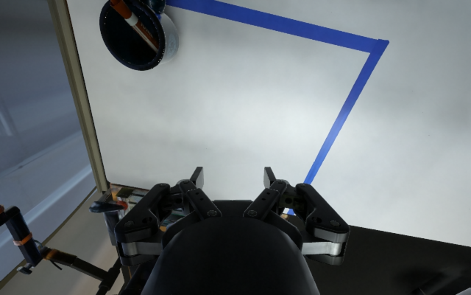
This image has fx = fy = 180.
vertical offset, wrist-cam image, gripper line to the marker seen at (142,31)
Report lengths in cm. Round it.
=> 19 cm up
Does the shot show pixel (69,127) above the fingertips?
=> Yes
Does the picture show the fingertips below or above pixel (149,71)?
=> Below
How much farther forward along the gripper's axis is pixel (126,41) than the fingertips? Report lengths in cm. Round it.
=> 18 cm
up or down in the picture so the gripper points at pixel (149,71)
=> Up
